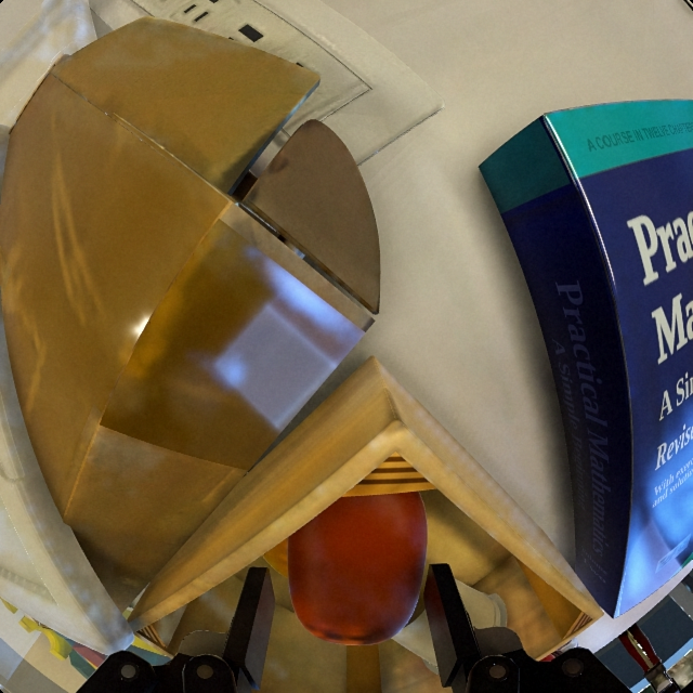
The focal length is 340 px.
(1) Looking at the gripper, is the spot at pixel (426, 403) off to its left or its right?
Solution: Right
(2) Give the two-axis move, ignoring depth, that centers the gripper on the spot at pixel (434, 54).
Solution: 36 mm to the right / 197 mm up
(3) which way to nudge the arm for the spot at pixel (566, 76), left or right
Solution: Right
(4) Going 50 mm along the direction the fingers point: short of the spot at pixel (566, 76) still? Write 1 for yes and 0 for no.
Solution: 0
(5) What is the remaining forward travel for the fingers to reach the spot at pixel (434, 54)?
Solution: 39 mm
(6) Determine if the end effector, advanced 18 mm along its pointing direction, would still be short of the spot at pixel (426, 403). Write 1 for yes and 0 for no.
Solution: 1
